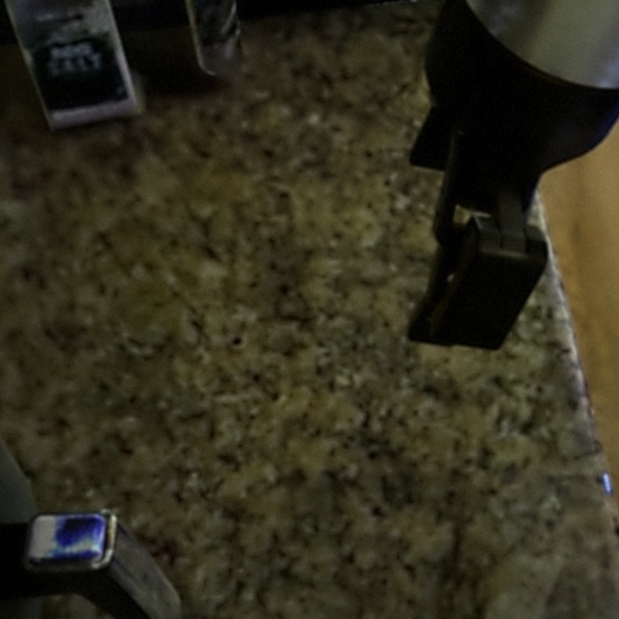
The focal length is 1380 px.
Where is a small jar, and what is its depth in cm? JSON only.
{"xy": [223, 44], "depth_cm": 97.3}
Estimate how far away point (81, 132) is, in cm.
97.2
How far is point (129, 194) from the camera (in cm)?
94.3
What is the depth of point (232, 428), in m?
0.850
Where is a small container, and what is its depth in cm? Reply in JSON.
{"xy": [70, 86], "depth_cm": 93.7}
